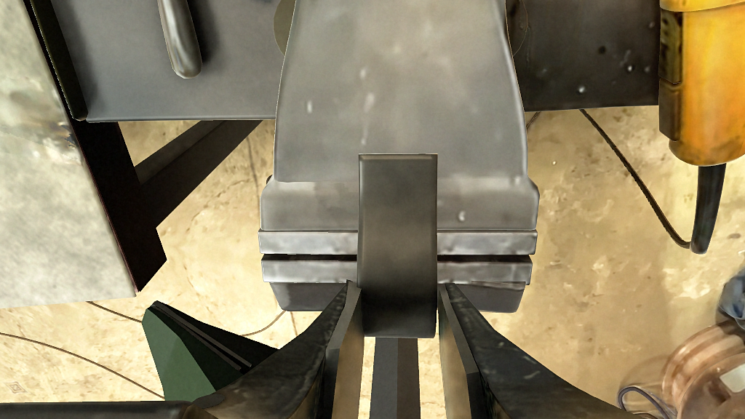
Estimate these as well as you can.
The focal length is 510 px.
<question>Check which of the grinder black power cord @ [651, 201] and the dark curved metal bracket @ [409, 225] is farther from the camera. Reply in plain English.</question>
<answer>Comparing how far the grinder black power cord @ [651, 201] and the dark curved metal bracket @ [409, 225] are from the camera, the farther is the grinder black power cord.</answer>
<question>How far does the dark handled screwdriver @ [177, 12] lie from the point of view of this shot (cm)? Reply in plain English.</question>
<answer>Relative to the camera, the dark handled screwdriver @ [177, 12] sits at a depth of 34.3 cm.</answer>
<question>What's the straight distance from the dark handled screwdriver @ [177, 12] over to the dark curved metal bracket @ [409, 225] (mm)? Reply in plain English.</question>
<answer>Measured in 3D, the distance from the dark handled screwdriver @ [177, 12] to the dark curved metal bracket @ [409, 225] is 281 mm.</answer>
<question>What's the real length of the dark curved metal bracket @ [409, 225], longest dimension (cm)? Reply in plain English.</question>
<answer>The longest visible dimension of the dark curved metal bracket @ [409, 225] is 5.2 cm.</answer>
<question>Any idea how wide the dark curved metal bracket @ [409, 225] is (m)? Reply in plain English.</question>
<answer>The breadth of the dark curved metal bracket @ [409, 225] is about 0.022 m.</answer>
